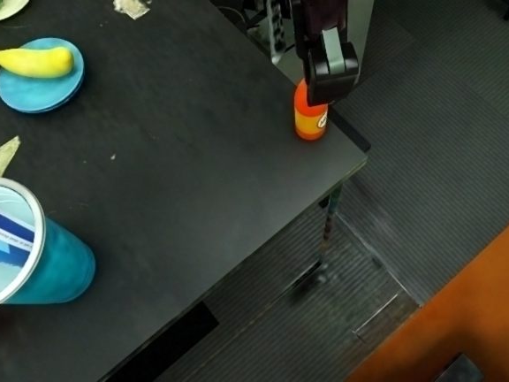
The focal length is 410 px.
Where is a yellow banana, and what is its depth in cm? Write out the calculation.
Pixel: (38, 68)
Edges: (28, 49), (28, 76)
Size in the image = 76 - 49 = 27 px
True size ≈ 2.9 cm
Distance = focal length * true size / size in the image = 410 * 2.9 / 27 = 44.0 cm
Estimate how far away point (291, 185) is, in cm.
43.0
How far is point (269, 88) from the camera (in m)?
0.470
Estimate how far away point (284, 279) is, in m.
1.137
